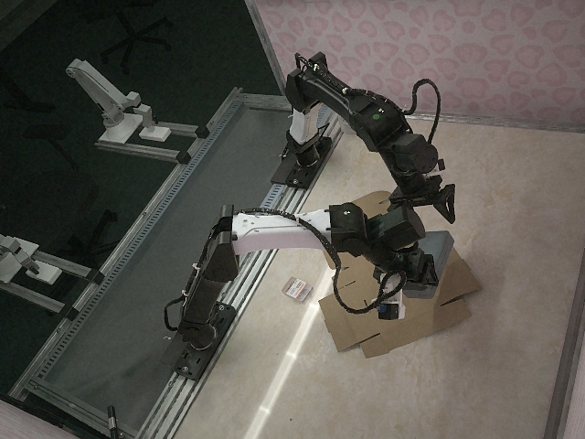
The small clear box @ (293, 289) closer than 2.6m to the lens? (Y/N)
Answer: Y
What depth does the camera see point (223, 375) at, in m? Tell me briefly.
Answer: From the lens, point (223, 375) is about 1.22m away.
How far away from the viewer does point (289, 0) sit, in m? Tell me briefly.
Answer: The depth of point (289, 0) is 1.54m.
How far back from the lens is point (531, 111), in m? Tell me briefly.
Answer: The camera sees point (531, 111) at a depth of 1.46m.
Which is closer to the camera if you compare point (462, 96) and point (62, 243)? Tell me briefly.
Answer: Of point (462, 96) and point (62, 243), the shallower in depth is point (462, 96).
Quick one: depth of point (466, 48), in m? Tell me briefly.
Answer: The camera sees point (466, 48) at a depth of 1.40m.
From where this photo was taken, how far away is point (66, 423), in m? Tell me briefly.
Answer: The depth of point (66, 423) is 2.18m.
